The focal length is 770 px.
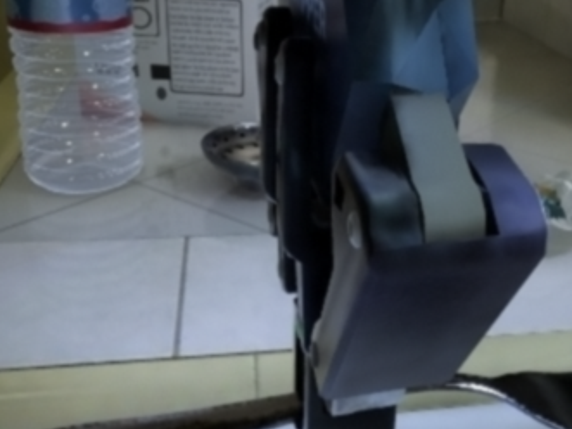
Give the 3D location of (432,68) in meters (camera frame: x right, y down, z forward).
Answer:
(0.023, -0.023, 0.116)

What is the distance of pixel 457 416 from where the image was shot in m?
0.316

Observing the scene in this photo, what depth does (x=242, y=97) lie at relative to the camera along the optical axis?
577 millimetres

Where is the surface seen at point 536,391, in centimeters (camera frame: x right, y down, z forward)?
(6.9, 4.9, 20.8)

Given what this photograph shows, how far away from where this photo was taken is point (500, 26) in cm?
99.2

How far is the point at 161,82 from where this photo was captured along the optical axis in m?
0.583

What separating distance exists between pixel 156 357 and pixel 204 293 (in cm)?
5.1

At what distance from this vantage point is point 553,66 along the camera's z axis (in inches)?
31.14

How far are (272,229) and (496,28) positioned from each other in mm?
863

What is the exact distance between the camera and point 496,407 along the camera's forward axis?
1.046 feet

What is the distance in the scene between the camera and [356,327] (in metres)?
0.118

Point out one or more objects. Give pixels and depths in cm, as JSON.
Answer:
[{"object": "plastic water bottle", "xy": [83, 63], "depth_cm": 43.7}]

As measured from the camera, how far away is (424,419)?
0.315 m
